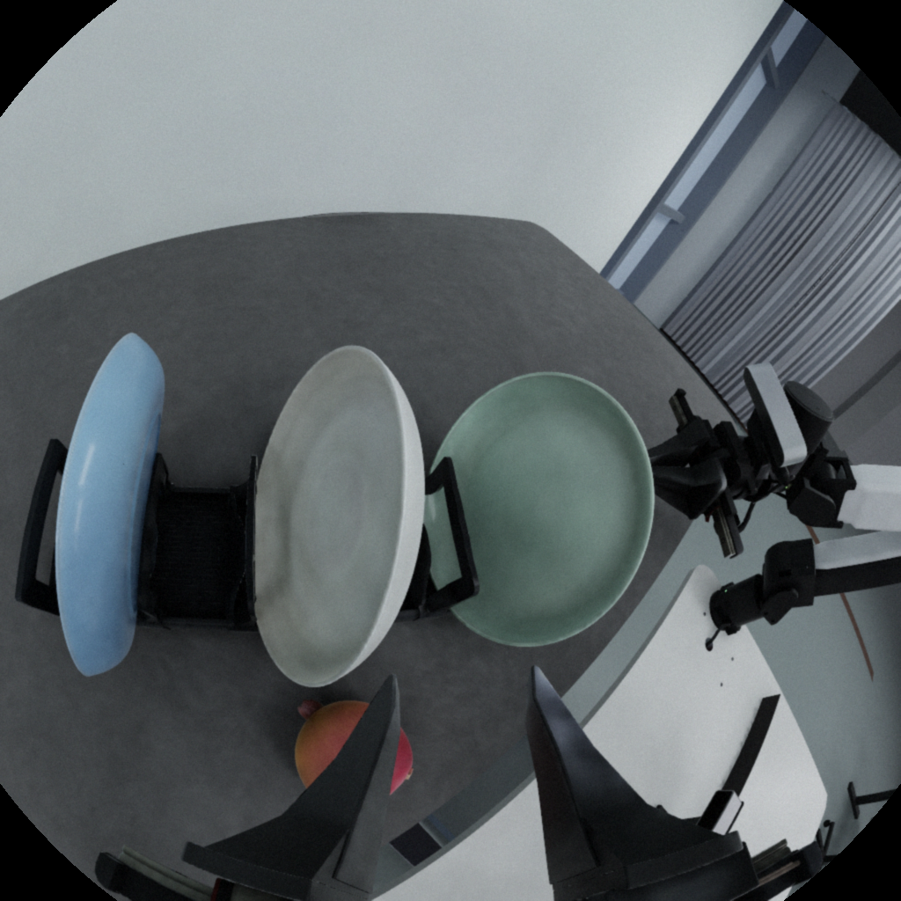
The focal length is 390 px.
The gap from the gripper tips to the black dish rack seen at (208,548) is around 24.1 cm.
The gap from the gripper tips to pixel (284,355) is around 38.3 cm.
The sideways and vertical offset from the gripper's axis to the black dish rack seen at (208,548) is 19.2 cm left and 5.3 cm down.
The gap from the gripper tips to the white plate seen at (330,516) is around 14.5 cm.
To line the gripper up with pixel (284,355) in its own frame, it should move 18.7 cm left and 6.8 cm up.
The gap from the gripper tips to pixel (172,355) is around 42.2 cm.
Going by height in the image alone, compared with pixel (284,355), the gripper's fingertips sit lower.
